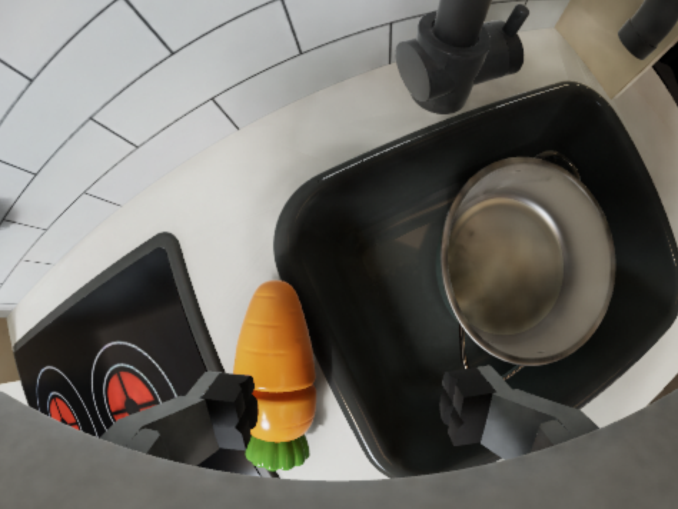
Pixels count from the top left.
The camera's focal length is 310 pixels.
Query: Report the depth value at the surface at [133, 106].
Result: Close to 108 mm.
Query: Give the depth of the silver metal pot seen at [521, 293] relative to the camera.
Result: 191 mm, roughly.
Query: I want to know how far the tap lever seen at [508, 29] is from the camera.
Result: Somewhere near 105 mm.
